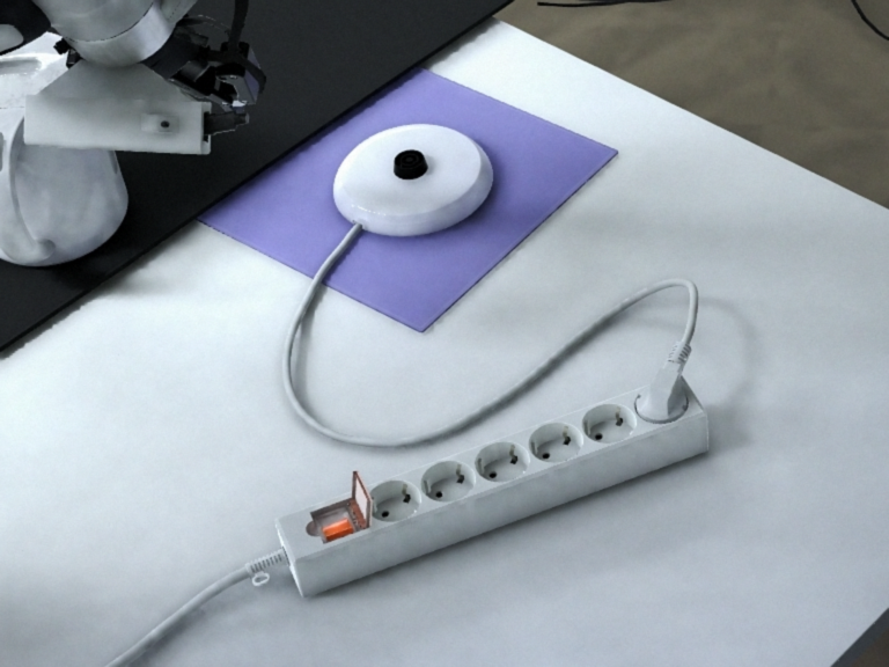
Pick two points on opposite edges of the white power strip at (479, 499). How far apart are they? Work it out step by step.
Real size ≈ 6.0 cm
Edge pixels: (462, 451), (491, 530)
Apparent size = √((491 − 462)² + (530 − 451)²) = 84 px
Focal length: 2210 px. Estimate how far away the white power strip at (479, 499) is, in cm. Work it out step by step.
Distance from the camera = focal length × real size ÷ apparent size = 2210 × 6.0 ÷ 84 = 157.9 cm
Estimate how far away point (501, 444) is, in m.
1.62
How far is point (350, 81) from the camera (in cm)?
199.4
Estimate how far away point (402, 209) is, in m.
1.85
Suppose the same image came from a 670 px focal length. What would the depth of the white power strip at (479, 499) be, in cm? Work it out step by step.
Distance from the camera = focal length × real size ÷ apparent size = 670 × 6.0 ÷ 84 = 47.9 cm
